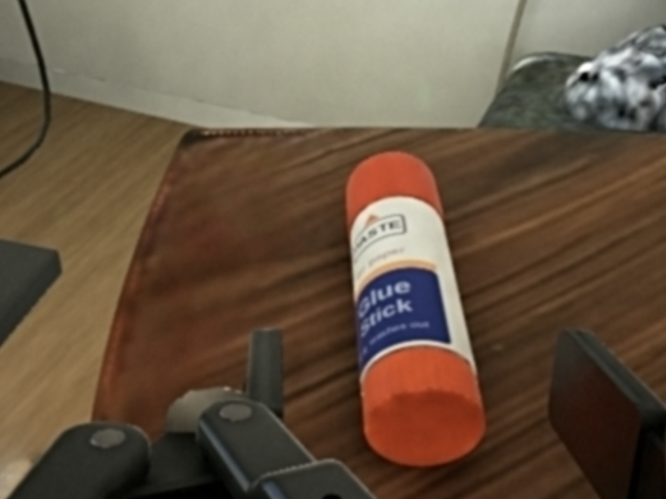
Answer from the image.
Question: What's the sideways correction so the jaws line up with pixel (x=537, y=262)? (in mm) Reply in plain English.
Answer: My estimate is 51 mm right.

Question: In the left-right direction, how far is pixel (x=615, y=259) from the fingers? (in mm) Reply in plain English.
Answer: From here, 75 mm right.

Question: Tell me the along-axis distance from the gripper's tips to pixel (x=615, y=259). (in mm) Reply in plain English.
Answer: Looks like 75 mm.

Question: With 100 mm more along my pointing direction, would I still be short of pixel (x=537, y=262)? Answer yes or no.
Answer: No

